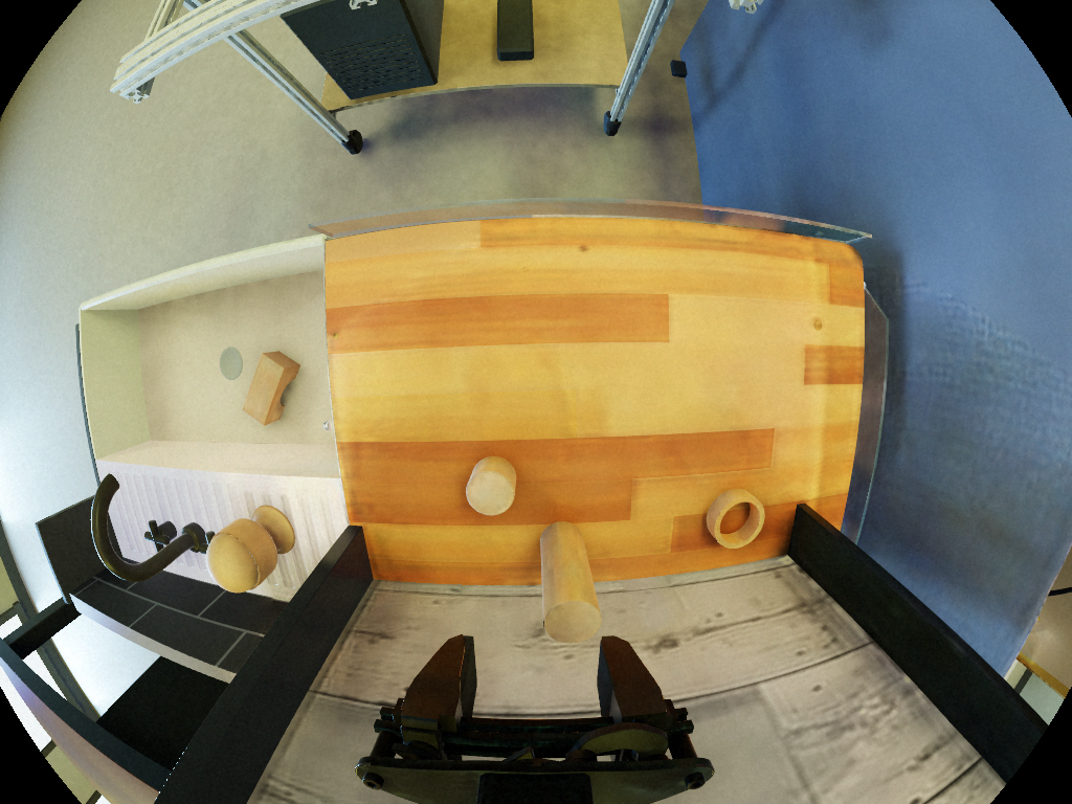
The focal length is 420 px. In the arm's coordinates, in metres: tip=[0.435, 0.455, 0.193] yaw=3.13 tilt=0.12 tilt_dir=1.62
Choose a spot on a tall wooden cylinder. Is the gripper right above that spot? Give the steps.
Tall wooden cylinder: pixel (572, 568)
Where the gripper would land: (534, 522)
Error right in the image ≈ 0.020 m
Error up in the image ≈ 0.001 m
Image right, in the arm's axes = (cos(yaw), sin(yaw)) = (cos(3.13), sin(3.13)) = (-1.000, 0.012)
Image up, in the arm's axes = (-sin(yaw), cos(yaw)) = (-0.012, -1.000)
Move = error right × image right + error up × image up = 0.020 × (-1.000, 0.012) + 0.001 × (-0.012, -1.000) = (-0.020, -0.001) m
Target = tip + move = (0.435, 0.455) + (-0.020, -0.001) = (0.415, 0.454) m
Distance to move = √((-0.020)² + (-0.001)²) = 0.02002 m
Lined up (within 0.02 m)? 0.02002 ≥ 0.02, so no
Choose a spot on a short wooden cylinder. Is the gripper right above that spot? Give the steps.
Short wooden cylinder: pixel (500, 475)
Where the gripper would land: (534, 522)
Error right in the image ≈ -0.020 m
Error up in the image ≈ 0.044 m
Image right, in the arm's axes = (cos(yaw), sin(yaw)) = (cos(3.13), sin(3.13)) = (-1.000, 0.012)
Image up, in the arm's axes = (-sin(yaw), cos(yaw)) = (-0.012, -1.000)
Move = error right × image right + error up × image up = -0.020 × (-1.000, 0.012) + 0.044 × (-0.012, -1.000) = (0.019, -0.044) m
Target = tip + move = (0.435, 0.455) + (0.019, -0.044) = (0.454, 0.411) m
Distance to move = √(0.019² + (-0.044)²) = 0.048 m
Lined up (within 0.02 m)? 0.048 ≥ 0.02, so no
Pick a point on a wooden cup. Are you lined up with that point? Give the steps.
Wooden cup: pixel (273, 537)
Where the gripper would land: (534, 522)
Error right in the image ≈ -0.194 m
Error up in the image ≈ -0.017 m
Image right, in the arm's axes = (cos(yaw), sin(yaw)) = (cos(3.13), sin(3.13)) = (-1.000, 0.012)
Image up, in the arm's axes = (-sin(yaw), cos(yaw)) = (-0.012, -1.000)
Move = error right × image right + error up × image up = -0.194 × (-1.000, 0.012) + (-0.017) × (-0.012, -1.000) = (0.194, 0.015) m
Target = tip + move = (0.435, 0.455) + (0.194, 0.015) = (0.629, 0.470) m
Distance to move = √(0.194² + 0.015²) = 0.195 m
Lined up (within 0.02 m)? 0.195 ≥ 0.02, so no
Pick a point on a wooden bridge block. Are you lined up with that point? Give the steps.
Wooden bridge block: pixel (265, 405)
Where the gripper would land: (534, 522)
Error right in the image ≈ -0.242 m
Error up in the image ≈ 0.068 m
Image right, in the arm's axes = (cos(yaw), sin(yaw)) = (cos(3.13), sin(3.13)) = (-1.000, 0.012)
Image up, in the arm's axes = (-sin(yaw), cos(yaw)) = (-0.012, -1.000)
Move = error right × image right + error up × image up = -0.242 × (-1.000, 0.012) + 0.068 × (-0.012, -1.000) = (0.241, -0.071) m
Target = tip + move = (0.435, 0.455) + (0.241, -0.071) = (0.676, 0.384) m
Distance to move = √(0.241² + (-0.071)²) = 0.251 m
Lined up (within 0.02 m)? 0.251 ≥ 0.02, so no
